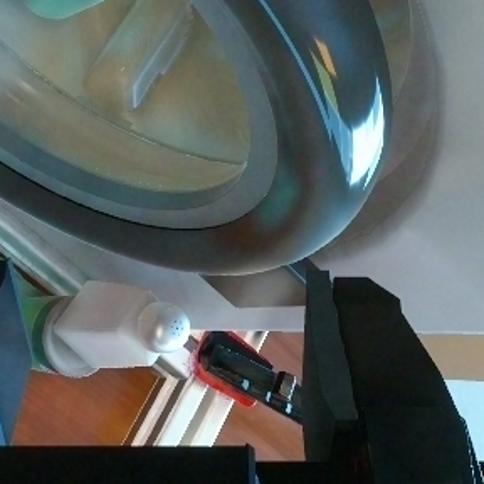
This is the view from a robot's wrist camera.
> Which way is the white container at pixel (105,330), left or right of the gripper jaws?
Left
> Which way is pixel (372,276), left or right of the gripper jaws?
Right
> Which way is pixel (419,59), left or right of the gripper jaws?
Right
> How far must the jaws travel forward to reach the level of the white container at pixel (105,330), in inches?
8 inches
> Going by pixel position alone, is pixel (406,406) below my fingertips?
Yes
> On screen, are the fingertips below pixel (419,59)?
Yes
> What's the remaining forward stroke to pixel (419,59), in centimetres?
14 centimetres
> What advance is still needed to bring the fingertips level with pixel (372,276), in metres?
0.15 metres
